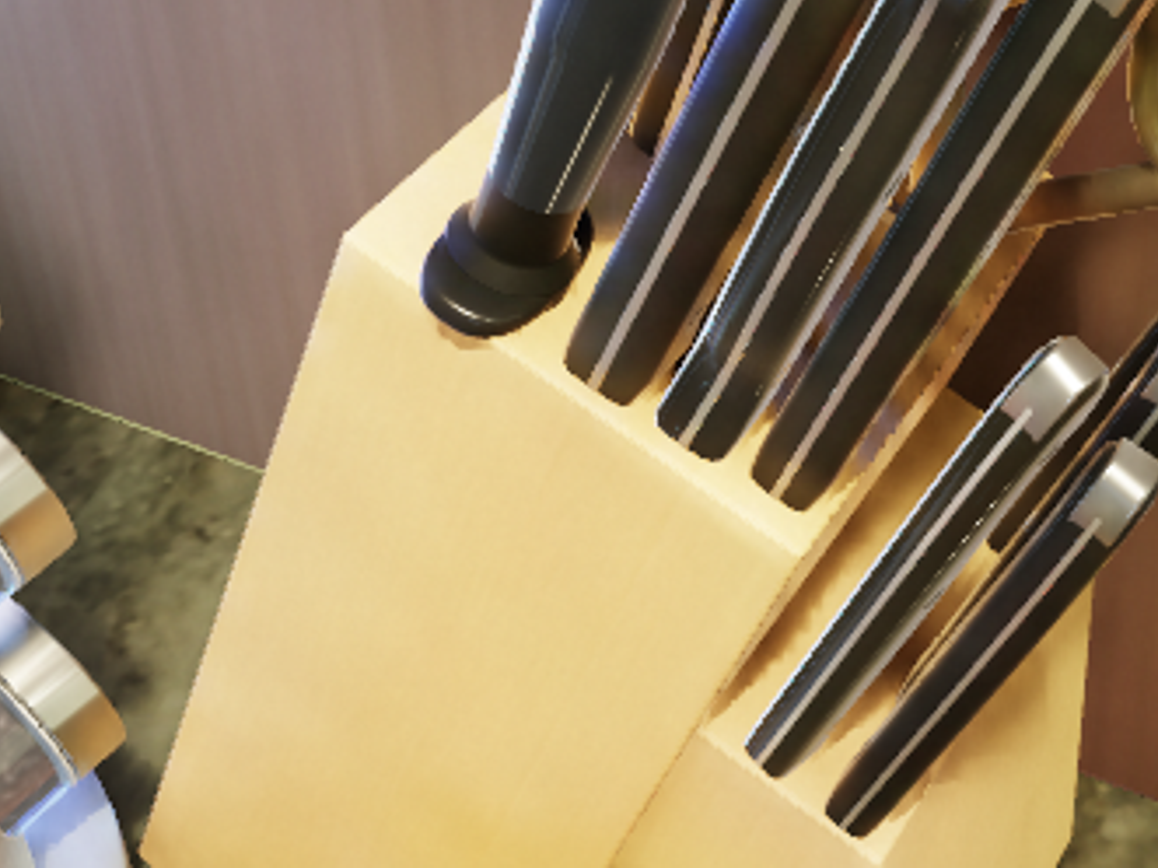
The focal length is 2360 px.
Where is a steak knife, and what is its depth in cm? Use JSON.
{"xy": [956, 516], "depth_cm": 35.0}
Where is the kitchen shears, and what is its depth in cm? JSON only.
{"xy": [1156, 183], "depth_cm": 38.5}
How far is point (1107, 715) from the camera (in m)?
0.553
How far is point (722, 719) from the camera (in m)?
0.411
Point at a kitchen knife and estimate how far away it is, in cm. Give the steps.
Position in the image: (925, 260)
Edges: (927, 167), (1006, 219)
Size in pixels = √((1006 - 927)² + (219 - 167)²) = 95 px
True size ≈ 1.3 cm
Depth = focal length × true size / size in pixels = 2360 × 1.3 / 95 = 32.3 cm
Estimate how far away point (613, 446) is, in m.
0.370
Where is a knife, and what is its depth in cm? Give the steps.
Position in the image: (834, 190)
Edges: (819, 111), (911, 164)
Size in pixels = √((911 - 819)² + (164 - 111)²) = 106 px
True size ≈ 1.5 cm
Depth = focal length × true size / size in pixels = 2360 × 1.5 / 106 = 33.4 cm
